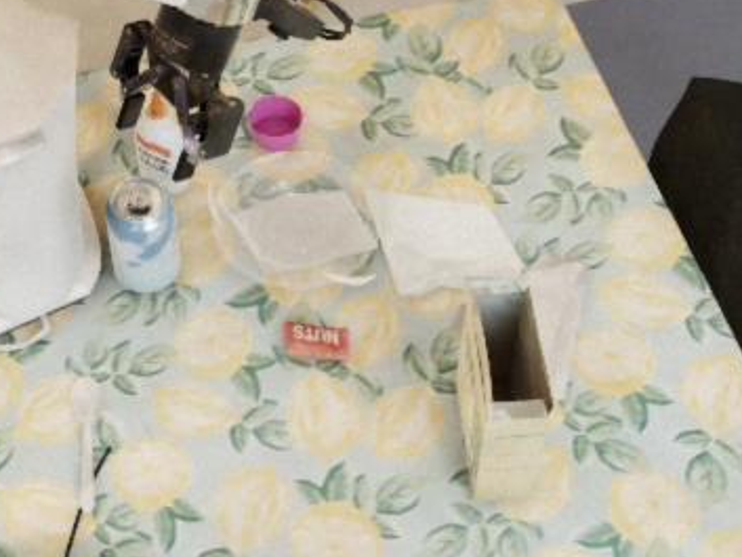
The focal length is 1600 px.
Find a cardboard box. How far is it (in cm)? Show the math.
Location: (509, 398)
Edge pixels: (487, 277), (519, 498)
Apparent size = sqrt((519 - 487)^2 + (498 - 277)^2) = 223 px
True size: about 20.8 cm
Distance = focal length * true size / apparent size = 1600 * 20.8 / 223 = 149.2 cm
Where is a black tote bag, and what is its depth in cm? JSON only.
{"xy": [732, 150], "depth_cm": 160.3}
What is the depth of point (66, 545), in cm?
142.8
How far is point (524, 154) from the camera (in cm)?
168.4
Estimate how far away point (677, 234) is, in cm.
161.6
